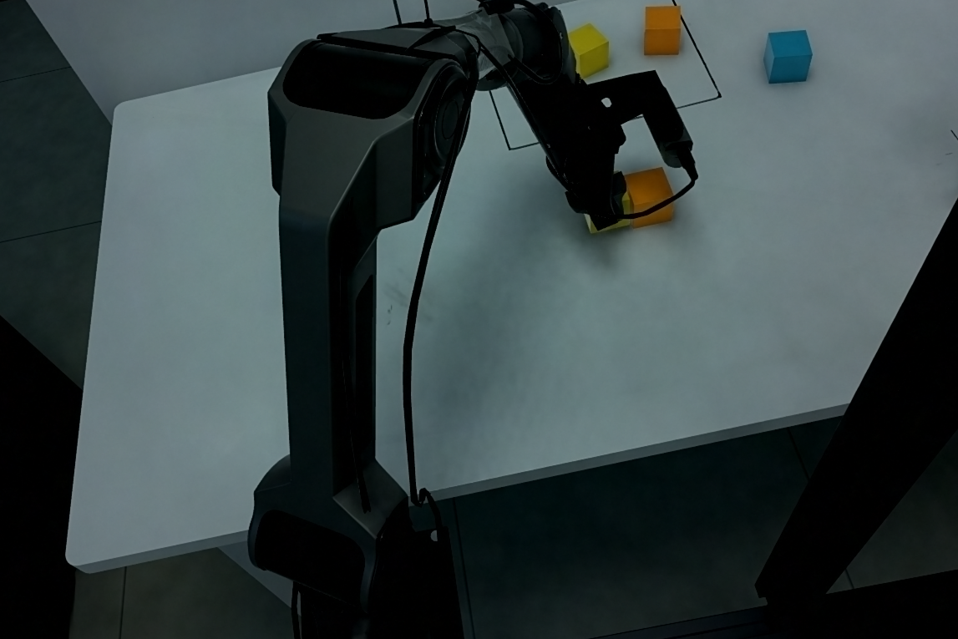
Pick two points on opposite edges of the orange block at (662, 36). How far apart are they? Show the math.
True size ≈ 5.6 cm
Edge pixels: (662, 5), (662, 55)
Apparent size = 55 − 5 = 50 px
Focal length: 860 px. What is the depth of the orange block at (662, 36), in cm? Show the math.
Depth = focal length × true size / apparent size = 860 × 5.6 / 50 = 96.3 cm
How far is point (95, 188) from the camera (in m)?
2.099
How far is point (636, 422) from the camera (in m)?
0.758
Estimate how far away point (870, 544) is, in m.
1.374
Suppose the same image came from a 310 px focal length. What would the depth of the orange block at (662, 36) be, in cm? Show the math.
Depth = focal length × true size / apparent size = 310 × 5.6 / 50 = 34.7 cm
